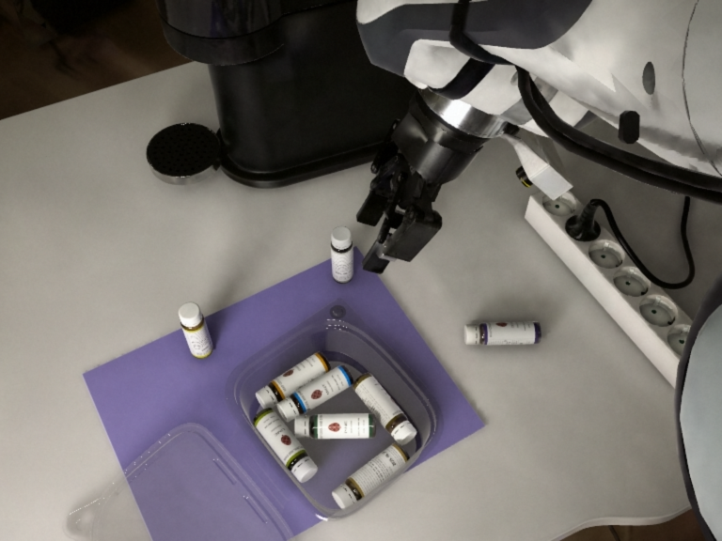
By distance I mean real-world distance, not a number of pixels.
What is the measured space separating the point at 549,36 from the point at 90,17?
217.0 cm

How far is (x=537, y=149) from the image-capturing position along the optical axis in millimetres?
649

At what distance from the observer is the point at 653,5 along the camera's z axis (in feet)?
0.946

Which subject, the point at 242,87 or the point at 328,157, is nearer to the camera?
the point at 242,87

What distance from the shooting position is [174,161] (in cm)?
94.2

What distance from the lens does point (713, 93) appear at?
0.259m

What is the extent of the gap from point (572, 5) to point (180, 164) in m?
0.695

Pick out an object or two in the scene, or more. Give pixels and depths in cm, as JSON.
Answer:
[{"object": "yellow banded bottle", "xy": [197, 341], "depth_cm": 79.3}, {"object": "white bottle", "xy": [264, 423], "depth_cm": 75.5}]

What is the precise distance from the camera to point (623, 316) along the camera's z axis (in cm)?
83.4

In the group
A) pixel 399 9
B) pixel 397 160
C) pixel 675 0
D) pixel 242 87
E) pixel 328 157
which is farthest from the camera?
pixel 328 157

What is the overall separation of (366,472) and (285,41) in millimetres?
440

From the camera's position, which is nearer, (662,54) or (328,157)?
(662,54)

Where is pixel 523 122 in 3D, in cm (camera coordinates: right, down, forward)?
(10.8, -9.8, 52.1)

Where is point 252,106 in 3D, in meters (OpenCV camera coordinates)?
(-0.120, -0.181, 0.869)

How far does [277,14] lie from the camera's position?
77.8 cm

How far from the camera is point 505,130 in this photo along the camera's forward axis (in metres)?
0.635

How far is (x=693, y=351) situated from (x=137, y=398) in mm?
692

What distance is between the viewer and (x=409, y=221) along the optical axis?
0.657 m
